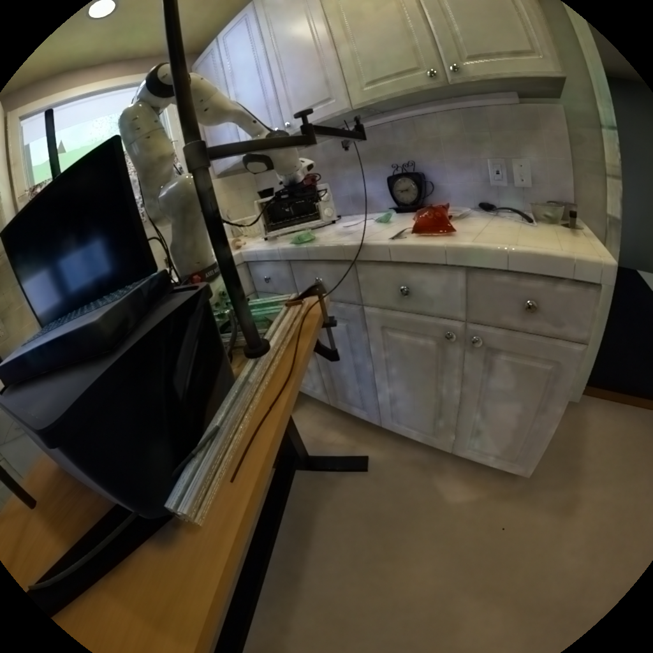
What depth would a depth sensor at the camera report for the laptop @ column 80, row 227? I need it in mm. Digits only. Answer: 322
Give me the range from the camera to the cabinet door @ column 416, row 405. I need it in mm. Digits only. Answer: 946
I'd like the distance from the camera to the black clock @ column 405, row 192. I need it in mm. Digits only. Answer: 1115
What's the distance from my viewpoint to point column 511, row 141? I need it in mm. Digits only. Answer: 742
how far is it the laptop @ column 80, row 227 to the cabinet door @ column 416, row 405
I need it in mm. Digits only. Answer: 1081
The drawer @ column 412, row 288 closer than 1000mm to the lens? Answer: Yes.
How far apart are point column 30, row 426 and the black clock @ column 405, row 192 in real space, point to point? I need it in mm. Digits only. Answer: 1357
